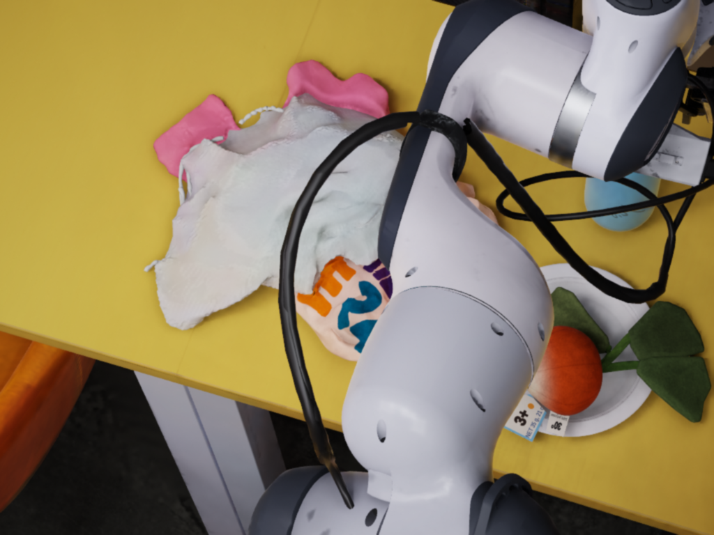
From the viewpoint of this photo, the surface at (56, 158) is 2.2 m away.
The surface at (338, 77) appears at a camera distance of 2.3 m.
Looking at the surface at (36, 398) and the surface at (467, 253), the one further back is the surface at (36, 398).
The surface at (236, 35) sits 2.3 m from the camera.
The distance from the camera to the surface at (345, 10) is 2.3 m.
